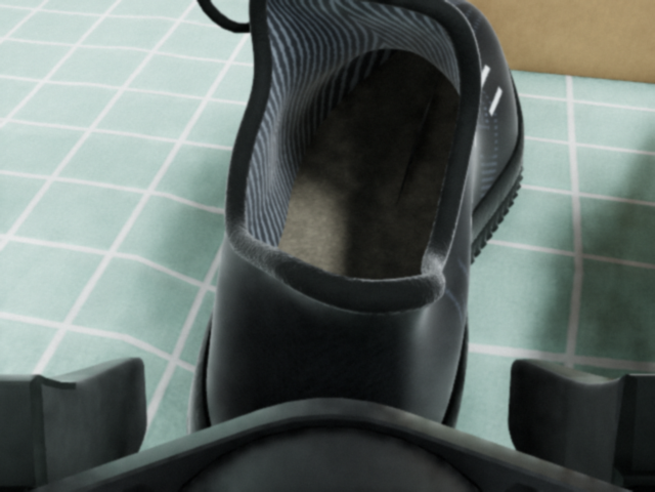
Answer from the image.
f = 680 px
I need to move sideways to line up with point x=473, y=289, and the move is 2.3 inches to the right.
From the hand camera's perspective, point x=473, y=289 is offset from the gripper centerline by 0.5 inches up.
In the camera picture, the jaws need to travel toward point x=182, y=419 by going down.
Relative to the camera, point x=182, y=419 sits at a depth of 9.0 inches.
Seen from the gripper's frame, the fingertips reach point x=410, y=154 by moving 1.4 inches to the right, 2.6 inches up and 4.8 inches forward.
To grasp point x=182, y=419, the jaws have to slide left.
